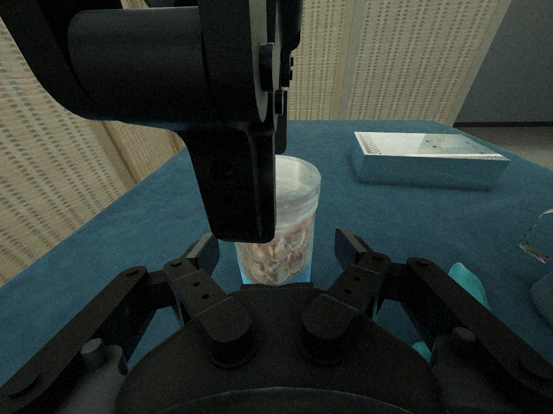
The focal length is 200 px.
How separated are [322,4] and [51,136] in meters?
0.966

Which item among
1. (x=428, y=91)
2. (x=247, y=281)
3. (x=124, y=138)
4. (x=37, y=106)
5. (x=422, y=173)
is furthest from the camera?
(x=428, y=91)

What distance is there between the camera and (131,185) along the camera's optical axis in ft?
2.315

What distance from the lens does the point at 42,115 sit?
1.604 ft

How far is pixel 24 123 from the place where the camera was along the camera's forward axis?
1.530 feet

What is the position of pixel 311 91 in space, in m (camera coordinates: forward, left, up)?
(0.912, -0.159, 0.525)

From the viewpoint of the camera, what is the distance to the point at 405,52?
2.568 feet

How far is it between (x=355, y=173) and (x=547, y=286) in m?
0.233

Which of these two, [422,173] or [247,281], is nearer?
[247,281]

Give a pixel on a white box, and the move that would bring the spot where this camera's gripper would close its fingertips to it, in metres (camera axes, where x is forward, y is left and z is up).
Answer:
[466, 164], offset (0.124, -0.262, 0.084)

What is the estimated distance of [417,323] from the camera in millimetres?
87

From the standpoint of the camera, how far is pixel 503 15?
69.3 centimetres

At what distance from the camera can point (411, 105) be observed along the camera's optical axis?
0.885m

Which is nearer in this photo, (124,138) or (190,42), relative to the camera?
(190,42)

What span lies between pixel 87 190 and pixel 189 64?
31.66 inches

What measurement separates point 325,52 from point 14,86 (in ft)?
3.092

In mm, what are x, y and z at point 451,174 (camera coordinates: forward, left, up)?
(287, -252, 47)

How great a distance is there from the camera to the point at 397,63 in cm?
80.7
